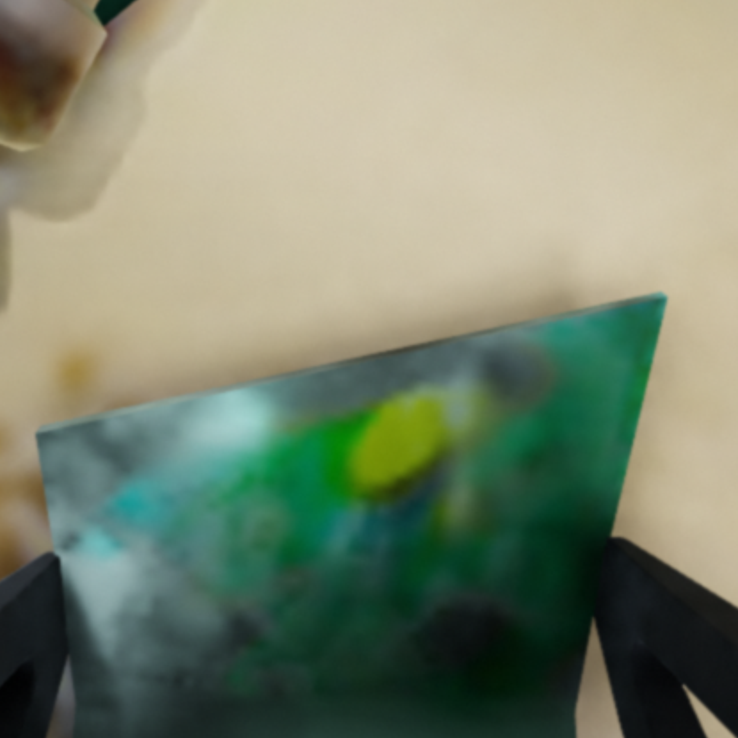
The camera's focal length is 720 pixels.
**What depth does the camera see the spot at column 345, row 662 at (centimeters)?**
11.4 cm.

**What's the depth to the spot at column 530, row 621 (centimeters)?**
11.4 cm.

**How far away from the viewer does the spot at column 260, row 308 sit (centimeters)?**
11.1 cm.

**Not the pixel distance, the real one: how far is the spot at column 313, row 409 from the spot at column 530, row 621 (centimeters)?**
4.9 cm.

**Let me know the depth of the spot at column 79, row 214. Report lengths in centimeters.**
10.7 cm.

